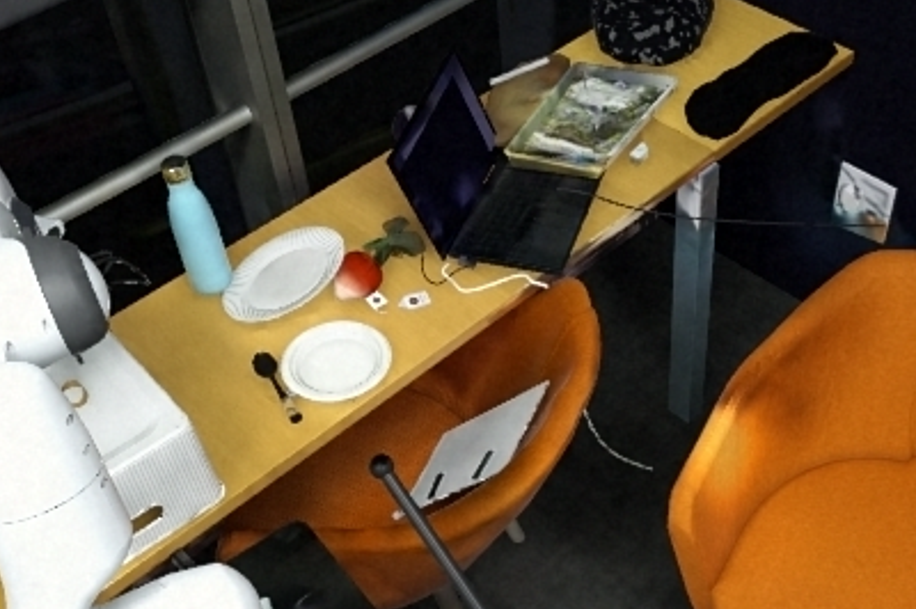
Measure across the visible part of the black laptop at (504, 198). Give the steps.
Actual span ≈ 34.9 cm
Opposite edges: (410, 121), (569, 252)
Apparent span = √((569 − 410)² + (252 − 121)²) = 206 px
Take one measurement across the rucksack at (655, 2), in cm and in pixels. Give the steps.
Actual span ≈ 24.8 cm
Opposite edges: (593, 2), (714, 2)
Apparent span = 714 − 593 = 121 px
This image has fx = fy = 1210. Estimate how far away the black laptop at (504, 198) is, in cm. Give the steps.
Depth = focal length × actual span ÷ apparent span = 1210 × 34.9 ÷ 206 = 205.0 cm
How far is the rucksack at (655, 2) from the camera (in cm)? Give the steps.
Depth = focal length × actual span ÷ apparent span = 1210 × 24.8 ÷ 121 = 248.0 cm
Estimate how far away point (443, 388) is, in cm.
225.4
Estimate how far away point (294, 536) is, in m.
1.679
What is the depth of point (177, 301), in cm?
204.2
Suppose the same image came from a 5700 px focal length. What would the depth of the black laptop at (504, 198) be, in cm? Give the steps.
Depth = focal length × actual span ÷ apparent span = 5700 × 34.9 ÷ 206 = 965.7 cm
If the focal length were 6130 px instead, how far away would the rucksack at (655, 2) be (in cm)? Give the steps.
Depth = focal length × actual span ÷ apparent span = 6130 × 24.8 ÷ 121 = 1256.4 cm
